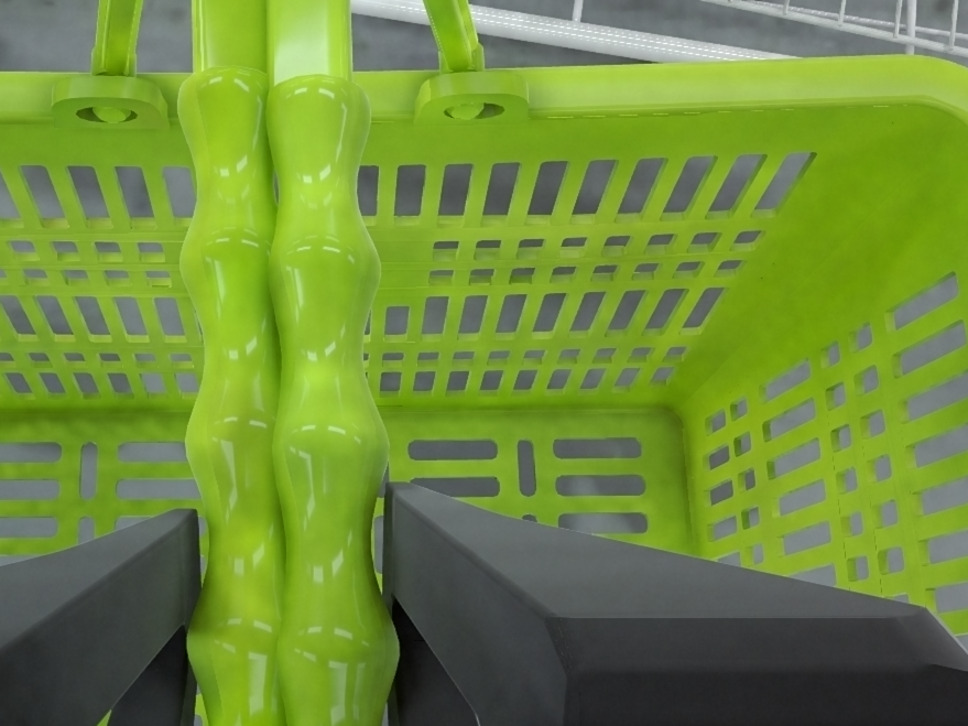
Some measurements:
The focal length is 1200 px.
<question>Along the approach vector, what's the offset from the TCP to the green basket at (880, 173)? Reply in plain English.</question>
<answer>Around 18.9 centimetres forward.</answer>
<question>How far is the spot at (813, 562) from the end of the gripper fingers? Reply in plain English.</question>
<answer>It's 26.6 centimetres.</answer>
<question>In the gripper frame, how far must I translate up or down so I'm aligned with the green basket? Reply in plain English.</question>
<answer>You need 0.3 centimetres up.</answer>
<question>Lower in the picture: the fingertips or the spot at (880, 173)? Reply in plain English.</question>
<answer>In the picture, the fingertips appear lower than the spot at (880, 173).</answer>
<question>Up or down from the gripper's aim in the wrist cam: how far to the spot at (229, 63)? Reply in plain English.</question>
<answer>Should be 5.0 centimetres up.</answer>
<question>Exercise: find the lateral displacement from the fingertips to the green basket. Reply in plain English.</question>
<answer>My estimate is 14.6 centimetres right.</answer>
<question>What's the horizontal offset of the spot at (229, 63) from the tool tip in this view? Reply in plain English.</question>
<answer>It comes to 0.6 centimetres left.</answer>
